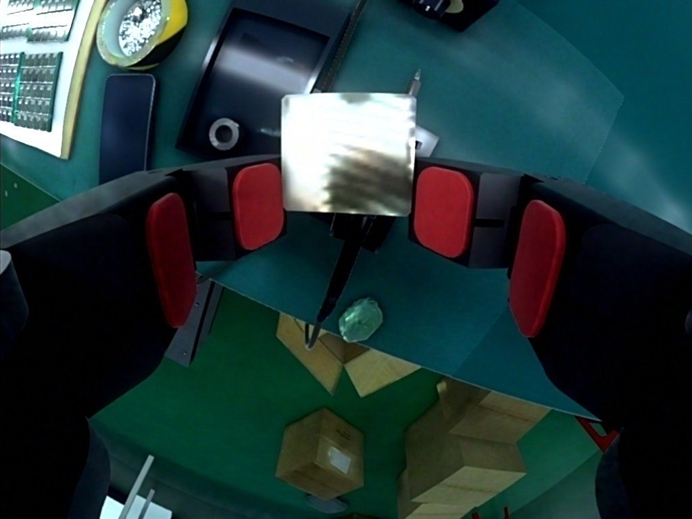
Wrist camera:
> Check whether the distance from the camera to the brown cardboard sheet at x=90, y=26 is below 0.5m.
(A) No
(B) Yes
(B) Yes
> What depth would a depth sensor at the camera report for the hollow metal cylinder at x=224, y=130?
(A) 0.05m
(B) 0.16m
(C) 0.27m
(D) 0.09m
(C) 0.27m
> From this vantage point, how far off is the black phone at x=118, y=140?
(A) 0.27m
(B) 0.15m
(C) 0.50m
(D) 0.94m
(A) 0.27m
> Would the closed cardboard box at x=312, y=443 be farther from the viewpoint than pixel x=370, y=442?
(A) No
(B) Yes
(A) No
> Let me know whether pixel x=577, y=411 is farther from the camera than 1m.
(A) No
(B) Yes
(A) No
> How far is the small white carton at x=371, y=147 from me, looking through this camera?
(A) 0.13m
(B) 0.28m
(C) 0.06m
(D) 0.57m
(A) 0.13m
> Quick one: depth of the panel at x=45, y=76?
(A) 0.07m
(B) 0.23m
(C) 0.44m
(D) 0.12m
(B) 0.23m
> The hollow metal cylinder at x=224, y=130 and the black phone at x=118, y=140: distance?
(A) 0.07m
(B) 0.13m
(B) 0.13m
